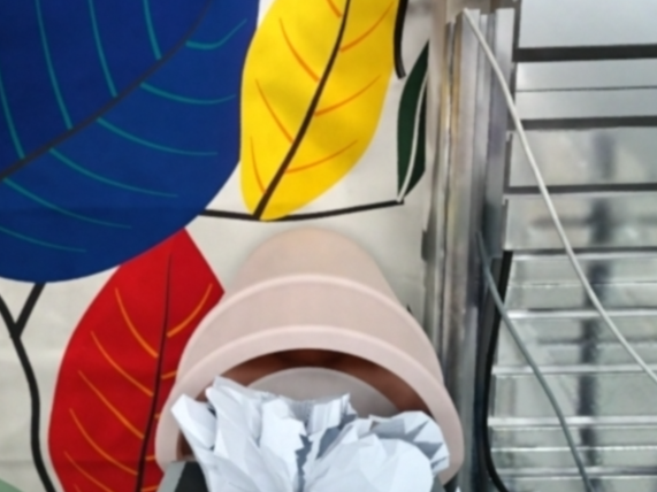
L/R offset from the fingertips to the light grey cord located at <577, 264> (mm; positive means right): +149
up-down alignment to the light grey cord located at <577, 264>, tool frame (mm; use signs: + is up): +42
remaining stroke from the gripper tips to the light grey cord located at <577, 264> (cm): 8.8
